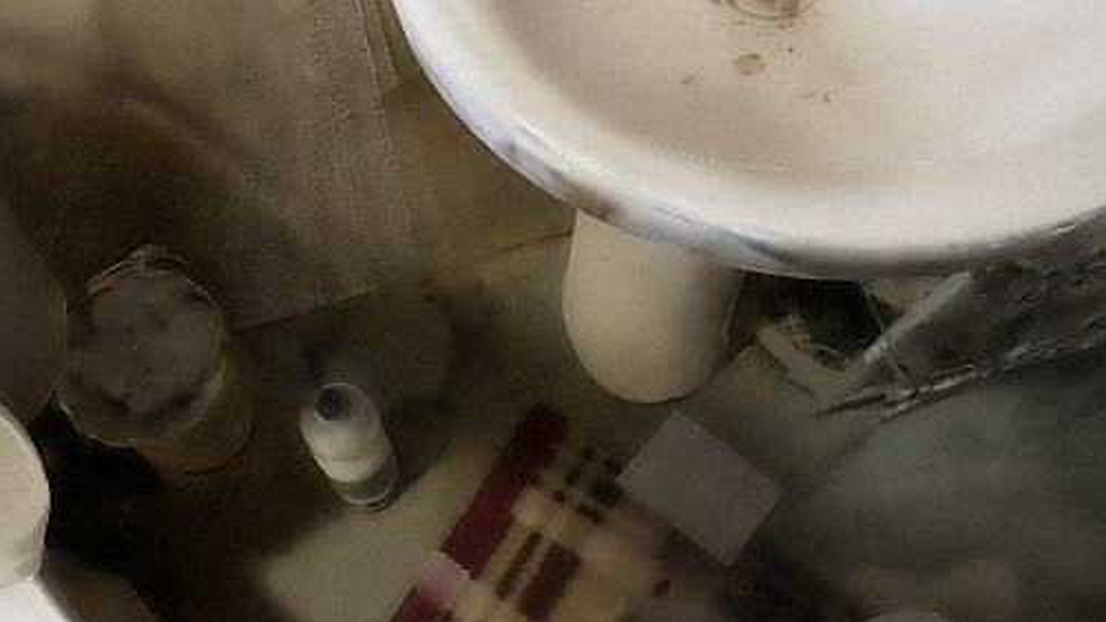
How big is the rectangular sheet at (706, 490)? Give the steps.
Actual size ~ 14.9 cm
Edges: (645, 444), (756, 528)
Apparent size = sqrt((756 - 645)**2 + (528 - 444)**2) = 139 px
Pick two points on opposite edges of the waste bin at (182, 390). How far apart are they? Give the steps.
Actual size ~ 16.9 cm
Edges: (136, 444), (187, 280)
Apparent size = sqrt((187 - 136)**2 + (444 - 280)**2) = 172 px
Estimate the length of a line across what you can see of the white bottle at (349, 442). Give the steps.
Actual size ~ 7.3 cm
Edges: (314, 457), (384, 429)
Apparent size = sqrt((384 - 314)**2 + (457 - 429)**2) = 75 px
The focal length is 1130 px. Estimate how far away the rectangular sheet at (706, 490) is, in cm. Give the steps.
Depth = focal length * actual size / apparent size = 1130 * 14.9 / 139 = 121.1 cm
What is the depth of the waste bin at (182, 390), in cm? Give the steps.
Depth = focal length * actual size / apparent size = 1130 * 16.9 / 172 = 111.0 cm
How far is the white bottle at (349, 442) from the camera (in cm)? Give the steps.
Depth = focal length * actual size / apparent size = 1130 * 7.3 / 75 = 110.0 cm
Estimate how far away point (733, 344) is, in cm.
132.7
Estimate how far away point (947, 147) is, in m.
0.56
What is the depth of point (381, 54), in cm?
93.4
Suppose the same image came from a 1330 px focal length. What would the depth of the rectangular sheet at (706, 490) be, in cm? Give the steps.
Depth = focal length * actual size / apparent size = 1330 * 14.9 / 139 = 142.6 cm
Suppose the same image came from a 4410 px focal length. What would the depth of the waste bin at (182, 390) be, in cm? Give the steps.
Depth = focal length * actual size / apparent size = 4410 * 16.9 / 172 = 433.3 cm
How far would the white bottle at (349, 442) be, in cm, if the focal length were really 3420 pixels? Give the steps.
Depth = focal length * actual size / apparent size = 3420 * 7.3 / 75 = 332.9 cm
